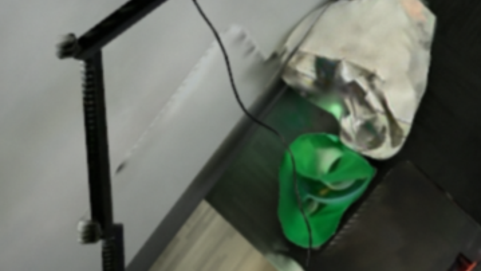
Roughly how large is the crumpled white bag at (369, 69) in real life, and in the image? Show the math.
Real span ≈ 31.9 cm
Opposite edges: (336, 116), (418, 0)
Span in pixels = √((418 − 336)² + (116 − 0)²) = 142 px
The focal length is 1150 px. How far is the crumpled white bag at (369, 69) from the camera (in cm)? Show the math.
Distance = focal length × real span ÷ span in pixels = 1150 × 31.9 ÷ 142 = 258.3 cm
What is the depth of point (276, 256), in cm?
278.0
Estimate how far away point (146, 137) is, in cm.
238.8
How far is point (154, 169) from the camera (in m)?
2.526
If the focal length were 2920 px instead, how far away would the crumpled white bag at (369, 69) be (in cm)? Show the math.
Distance = focal length × real span ÷ span in pixels = 2920 × 31.9 ÷ 142 = 656.0 cm
